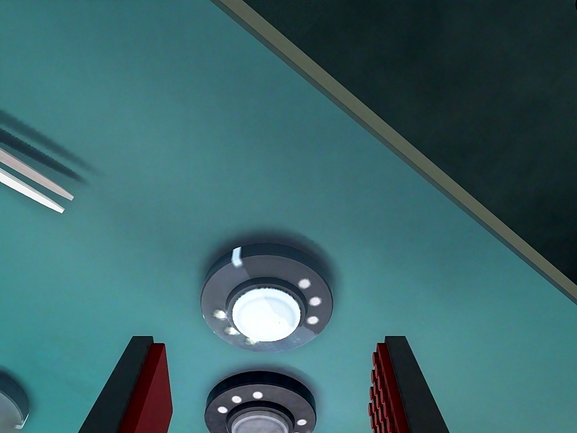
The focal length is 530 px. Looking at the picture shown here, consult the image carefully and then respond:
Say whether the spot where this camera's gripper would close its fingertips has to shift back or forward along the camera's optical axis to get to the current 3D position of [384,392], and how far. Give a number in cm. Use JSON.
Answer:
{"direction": "back", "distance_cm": 1.8}

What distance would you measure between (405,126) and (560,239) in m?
0.418

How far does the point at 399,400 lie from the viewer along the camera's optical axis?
0.105 meters

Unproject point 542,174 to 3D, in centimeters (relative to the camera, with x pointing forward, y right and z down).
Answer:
(97.7, 47.2, -7.8)

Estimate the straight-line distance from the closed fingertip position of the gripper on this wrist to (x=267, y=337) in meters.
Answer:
0.017

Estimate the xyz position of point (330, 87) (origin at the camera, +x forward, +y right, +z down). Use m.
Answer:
(0.132, 0.011, -0.032)

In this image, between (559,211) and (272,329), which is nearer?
(272,329)

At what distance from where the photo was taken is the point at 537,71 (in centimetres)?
87.3

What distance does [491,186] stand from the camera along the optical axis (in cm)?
99.2

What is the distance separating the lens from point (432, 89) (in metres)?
0.889

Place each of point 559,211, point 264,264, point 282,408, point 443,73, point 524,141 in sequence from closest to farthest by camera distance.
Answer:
1. point 264,264
2. point 282,408
3. point 443,73
4. point 524,141
5. point 559,211

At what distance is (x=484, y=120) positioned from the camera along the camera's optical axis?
91.9 centimetres

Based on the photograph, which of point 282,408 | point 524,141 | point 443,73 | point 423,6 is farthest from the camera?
point 524,141

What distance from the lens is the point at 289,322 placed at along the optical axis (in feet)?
0.459

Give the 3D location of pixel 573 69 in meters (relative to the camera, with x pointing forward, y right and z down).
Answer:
(0.871, 0.471, -0.243)

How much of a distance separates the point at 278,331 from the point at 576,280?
45.47 inches

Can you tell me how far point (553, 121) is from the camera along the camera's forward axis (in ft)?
3.020

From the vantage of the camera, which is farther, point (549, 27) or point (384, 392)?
point (549, 27)

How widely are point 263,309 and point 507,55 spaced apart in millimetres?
857

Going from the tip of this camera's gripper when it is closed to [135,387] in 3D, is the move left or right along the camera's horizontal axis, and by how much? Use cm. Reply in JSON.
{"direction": "left", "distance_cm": 2.7}

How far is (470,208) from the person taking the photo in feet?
0.485

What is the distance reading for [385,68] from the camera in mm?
870

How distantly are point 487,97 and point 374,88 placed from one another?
19.3cm

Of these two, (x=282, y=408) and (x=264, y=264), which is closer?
(x=264, y=264)

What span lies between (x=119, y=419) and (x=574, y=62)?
0.960 m

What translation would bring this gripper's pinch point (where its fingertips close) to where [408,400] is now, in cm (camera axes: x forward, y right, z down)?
(-2.3, 2.8, -0.2)

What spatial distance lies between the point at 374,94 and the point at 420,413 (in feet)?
2.751
